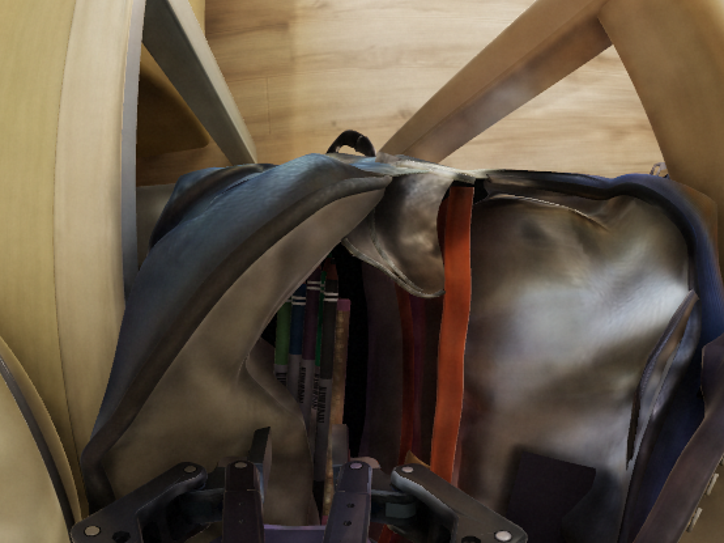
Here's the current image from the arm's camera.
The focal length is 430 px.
What lateral offset separates the spot at pixel 397,340 from the gripper's fingertips? Round it. -> 0.05 m to the right
Could you tell me the side and height adjustment to line the gripper up with the blue pencil at pixel 298,308? Round it. -> 0.00 m to the left, 0.06 m up
how far sideways is the spot at pixel 405,381 from the tool tip
Round it. -> 0.05 m to the right
Is the spot at pixel 331,343 found on the right side of the jaws from the camera's view? -> yes
I need to point straight at the purple pencil at pixel 306,363. How much left/right, how much up/down? Round it. -> 0.00 m to the right, 0.03 m up
Along the approach direction, how far is the spot at pixel 397,340 past the fingertips? Round it. -> 0.05 m
Report the distance the purple pencil at pixel 306,363 lies ahead of the fingertips along the gripper's heading. Round it. -> 0.04 m
distance from camera to the blue pencil at pixel 298,308? Round it. -> 0.23 m
